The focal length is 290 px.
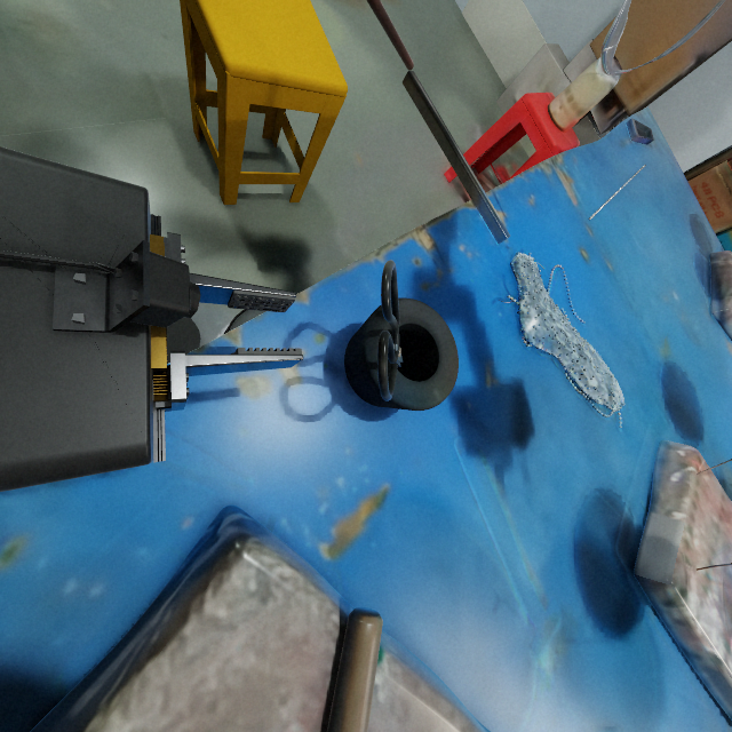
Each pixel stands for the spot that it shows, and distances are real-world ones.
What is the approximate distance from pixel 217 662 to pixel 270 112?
1.479 metres

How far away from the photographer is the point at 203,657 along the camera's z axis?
0.189 meters

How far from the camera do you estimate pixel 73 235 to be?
12.9 cm

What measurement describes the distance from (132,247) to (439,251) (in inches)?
16.25

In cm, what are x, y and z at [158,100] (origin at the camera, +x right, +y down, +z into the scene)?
(-72.7, -93.1, 101.8)

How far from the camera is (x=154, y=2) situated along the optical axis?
3.599 feet

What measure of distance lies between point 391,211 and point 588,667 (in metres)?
1.575

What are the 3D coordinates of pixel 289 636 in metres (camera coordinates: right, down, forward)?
(-0.056, 0.199, 0.214)

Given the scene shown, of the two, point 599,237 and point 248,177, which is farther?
point 248,177

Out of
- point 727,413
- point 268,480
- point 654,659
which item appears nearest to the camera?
point 268,480

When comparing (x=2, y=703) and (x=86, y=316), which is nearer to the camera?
(x=86, y=316)

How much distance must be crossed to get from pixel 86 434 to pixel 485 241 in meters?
0.578

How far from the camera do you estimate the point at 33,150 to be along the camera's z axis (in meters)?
0.821

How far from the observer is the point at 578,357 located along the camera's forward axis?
549mm

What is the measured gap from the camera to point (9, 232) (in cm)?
11.8

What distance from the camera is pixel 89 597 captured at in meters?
0.207

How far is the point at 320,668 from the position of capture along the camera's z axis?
0.716 feet
